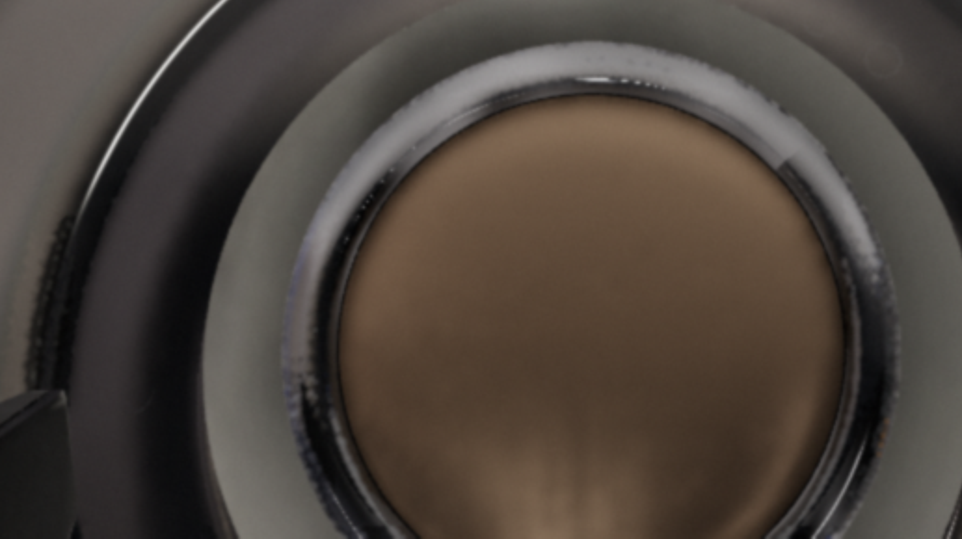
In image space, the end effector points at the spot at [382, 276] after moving up.
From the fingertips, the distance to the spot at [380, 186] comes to 1 inch.
